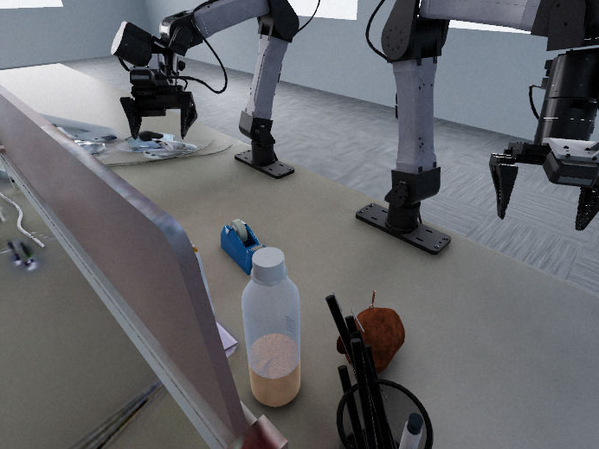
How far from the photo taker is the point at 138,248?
0.288 meters

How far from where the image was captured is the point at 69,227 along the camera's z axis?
52.4cm

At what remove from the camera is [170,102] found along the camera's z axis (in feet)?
2.451

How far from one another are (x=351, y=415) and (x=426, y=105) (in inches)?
19.77

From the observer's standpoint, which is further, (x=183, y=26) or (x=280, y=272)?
(x=183, y=26)

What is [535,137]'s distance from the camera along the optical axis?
1.516ft

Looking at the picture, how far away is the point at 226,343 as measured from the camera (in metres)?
0.537

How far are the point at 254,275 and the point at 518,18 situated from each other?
1.452 feet

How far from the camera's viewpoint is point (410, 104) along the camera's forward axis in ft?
2.065

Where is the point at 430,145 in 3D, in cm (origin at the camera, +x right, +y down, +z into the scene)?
(23.9, -14.4, 66.0)

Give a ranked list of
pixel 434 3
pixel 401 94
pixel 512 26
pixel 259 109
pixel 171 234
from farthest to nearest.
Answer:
1. pixel 259 109
2. pixel 401 94
3. pixel 434 3
4. pixel 512 26
5. pixel 171 234

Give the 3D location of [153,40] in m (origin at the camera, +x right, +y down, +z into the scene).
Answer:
(-0.293, -0.371, 0.725)

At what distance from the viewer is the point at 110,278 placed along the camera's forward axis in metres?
0.441

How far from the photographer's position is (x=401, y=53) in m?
0.587

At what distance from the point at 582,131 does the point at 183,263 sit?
1.537 feet

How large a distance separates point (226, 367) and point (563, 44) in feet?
1.589

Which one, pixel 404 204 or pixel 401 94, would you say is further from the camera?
pixel 404 204
